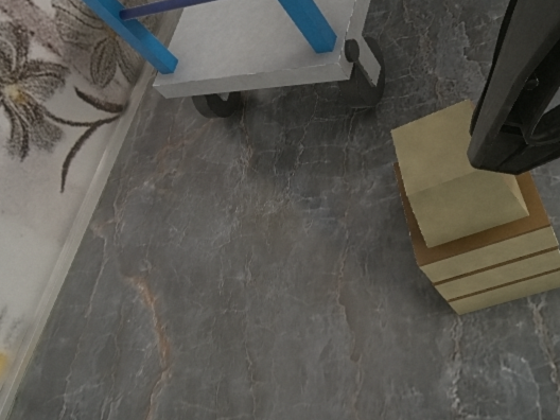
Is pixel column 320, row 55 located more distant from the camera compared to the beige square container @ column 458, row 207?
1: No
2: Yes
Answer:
2
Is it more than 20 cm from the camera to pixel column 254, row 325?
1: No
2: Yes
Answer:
2
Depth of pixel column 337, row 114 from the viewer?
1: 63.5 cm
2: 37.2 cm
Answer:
2
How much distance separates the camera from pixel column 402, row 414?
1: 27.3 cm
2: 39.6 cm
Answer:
1
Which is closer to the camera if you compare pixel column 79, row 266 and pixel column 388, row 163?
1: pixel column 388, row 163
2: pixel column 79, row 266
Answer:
1
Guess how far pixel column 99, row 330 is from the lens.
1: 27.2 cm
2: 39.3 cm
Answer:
2
